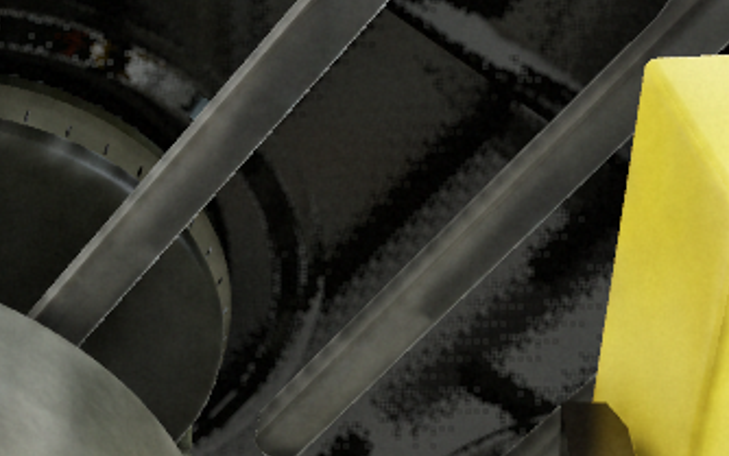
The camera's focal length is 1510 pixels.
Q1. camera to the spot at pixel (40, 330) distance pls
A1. The spot at pixel (40, 330) sits about 0.274 meters away.

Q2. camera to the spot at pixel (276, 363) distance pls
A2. The spot at pixel (276, 363) sits about 0.382 meters away.

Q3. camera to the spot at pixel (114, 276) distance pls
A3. The spot at pixel (114, 276) sits about 0.277 meters away.

